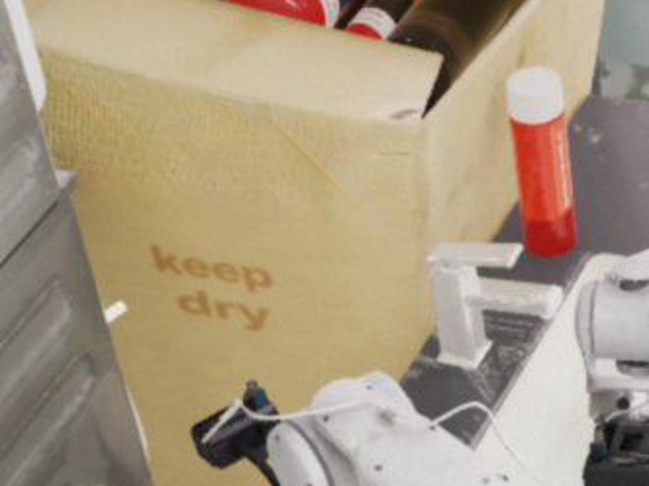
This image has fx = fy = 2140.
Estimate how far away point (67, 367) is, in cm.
216.1
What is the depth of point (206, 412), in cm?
257.9
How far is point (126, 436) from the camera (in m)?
2.287
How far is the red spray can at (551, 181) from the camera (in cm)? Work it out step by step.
Real size ≈ 5.8 cm
Edge pixels: (517, 185), (570, 180)
Apparent size = √((570 - 517)² + (185 - 180)²) = 53 px
Distance from the camera = focal length × real size / apparent size = 2140 × 5.8 / 53 = 234.2 cm
